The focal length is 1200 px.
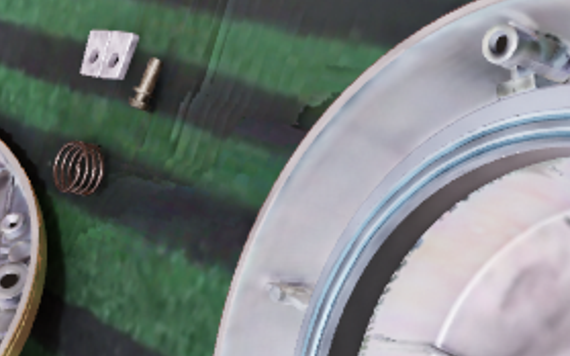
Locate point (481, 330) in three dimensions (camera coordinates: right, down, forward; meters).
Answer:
(0.048, 0.037, 0.298)

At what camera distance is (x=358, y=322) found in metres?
0.29

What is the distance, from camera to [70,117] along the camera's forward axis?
454 mm

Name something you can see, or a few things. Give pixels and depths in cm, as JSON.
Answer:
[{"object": "white bracket", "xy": [107, 60], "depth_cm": 43.5}, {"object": "small metal spring", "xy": [84, 152], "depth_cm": 42.4}]

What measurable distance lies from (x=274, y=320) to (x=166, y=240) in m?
0.10

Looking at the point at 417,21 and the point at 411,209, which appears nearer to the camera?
the point at 411,209

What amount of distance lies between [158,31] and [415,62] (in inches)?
6.22

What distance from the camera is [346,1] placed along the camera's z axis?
0.36 metres

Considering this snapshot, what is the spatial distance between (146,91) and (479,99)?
0.15 metres

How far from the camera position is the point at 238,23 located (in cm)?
39.3

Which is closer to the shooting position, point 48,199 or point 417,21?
point 417,21

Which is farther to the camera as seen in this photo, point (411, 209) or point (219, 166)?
point (219, 166)

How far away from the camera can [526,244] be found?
29.1cm

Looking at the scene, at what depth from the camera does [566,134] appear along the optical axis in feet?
0.81

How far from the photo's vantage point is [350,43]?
356 mm

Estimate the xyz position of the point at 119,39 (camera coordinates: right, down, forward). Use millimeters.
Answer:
(-59, -49, 431)

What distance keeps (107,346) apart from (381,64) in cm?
17.8

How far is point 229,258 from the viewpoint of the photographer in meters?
0.38
